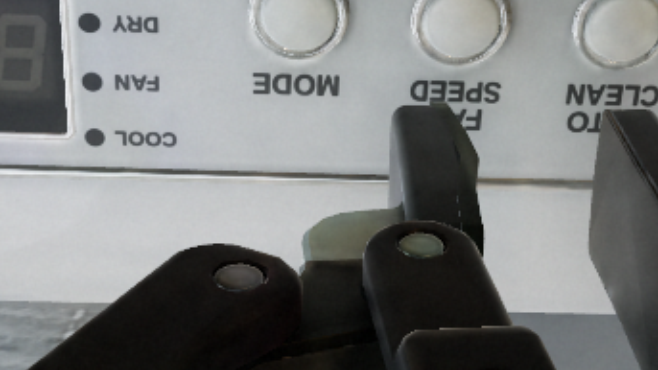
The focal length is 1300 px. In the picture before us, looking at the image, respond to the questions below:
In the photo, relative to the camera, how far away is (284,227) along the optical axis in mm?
221

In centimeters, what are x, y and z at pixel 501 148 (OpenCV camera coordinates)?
(2.8, -0.6, 21.4)

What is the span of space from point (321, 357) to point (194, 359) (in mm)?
15

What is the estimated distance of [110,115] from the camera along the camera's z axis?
0.693ft

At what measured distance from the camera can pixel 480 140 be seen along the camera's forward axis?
214mm

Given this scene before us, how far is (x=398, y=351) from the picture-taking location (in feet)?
0.359

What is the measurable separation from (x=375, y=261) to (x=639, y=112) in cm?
5.7

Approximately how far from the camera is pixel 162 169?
0.216 metres

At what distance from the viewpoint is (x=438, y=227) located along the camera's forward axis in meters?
0.131

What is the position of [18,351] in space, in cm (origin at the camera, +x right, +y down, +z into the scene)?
(-6.7, 3.6, 28.1)

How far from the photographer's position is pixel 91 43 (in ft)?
0.673

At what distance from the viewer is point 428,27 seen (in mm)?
202

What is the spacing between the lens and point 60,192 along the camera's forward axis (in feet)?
0.715

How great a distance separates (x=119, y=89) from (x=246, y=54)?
0.84 inches

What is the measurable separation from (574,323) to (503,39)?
8.5 centimetres

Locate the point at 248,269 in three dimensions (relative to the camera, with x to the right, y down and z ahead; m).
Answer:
(-0.008, 0.008, 0.123)
